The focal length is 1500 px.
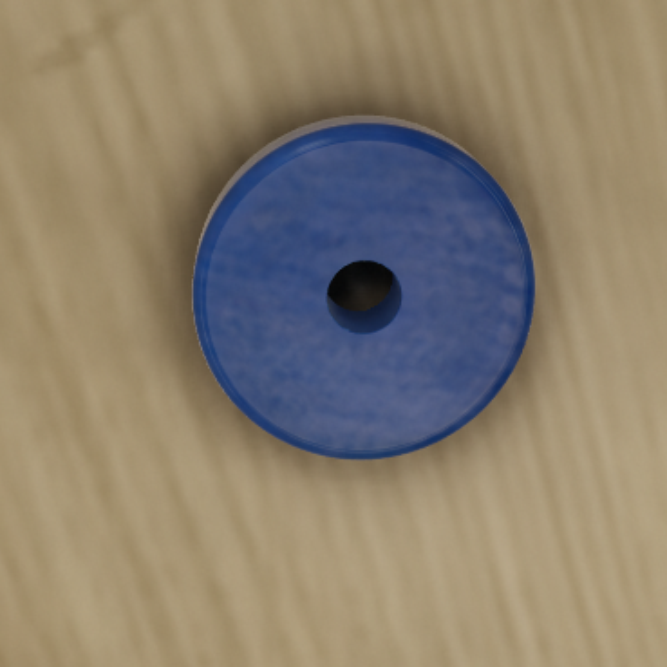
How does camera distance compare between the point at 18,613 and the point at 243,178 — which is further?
the point at 18,613

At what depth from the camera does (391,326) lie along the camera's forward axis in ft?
0.54

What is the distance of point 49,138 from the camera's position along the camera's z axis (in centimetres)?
16.6

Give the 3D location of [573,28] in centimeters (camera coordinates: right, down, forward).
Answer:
(2.6, -3.3, 16.6)

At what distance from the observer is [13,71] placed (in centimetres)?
16.4

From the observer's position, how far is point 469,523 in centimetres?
18.1

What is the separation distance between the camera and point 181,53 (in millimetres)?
164

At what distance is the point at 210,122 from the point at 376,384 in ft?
0.11

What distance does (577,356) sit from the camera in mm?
176

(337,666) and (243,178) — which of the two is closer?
(243,178)

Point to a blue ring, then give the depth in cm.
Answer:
[472,282], 16.3 cm

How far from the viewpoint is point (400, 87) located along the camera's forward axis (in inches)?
6.56

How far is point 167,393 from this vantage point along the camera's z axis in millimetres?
175

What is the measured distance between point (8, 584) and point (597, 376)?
2.95 inches

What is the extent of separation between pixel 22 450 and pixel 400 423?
45 mm

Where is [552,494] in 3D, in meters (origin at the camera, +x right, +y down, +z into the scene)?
(0.026, 0.019, 0.180)
